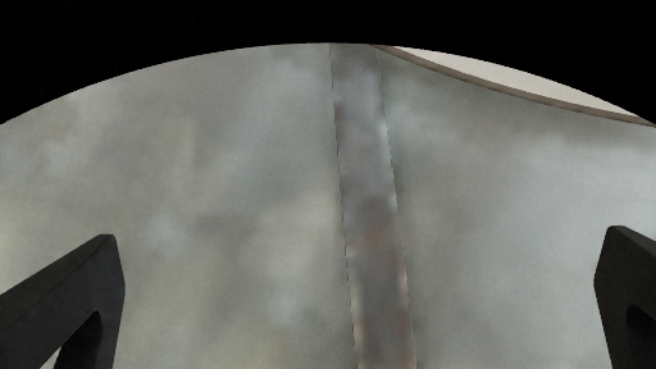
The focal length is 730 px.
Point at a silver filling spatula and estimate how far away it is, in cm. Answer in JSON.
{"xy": [361, 183], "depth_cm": 19.7}
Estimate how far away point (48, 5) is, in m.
0.02
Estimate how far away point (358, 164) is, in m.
0.20
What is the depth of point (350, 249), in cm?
19.9
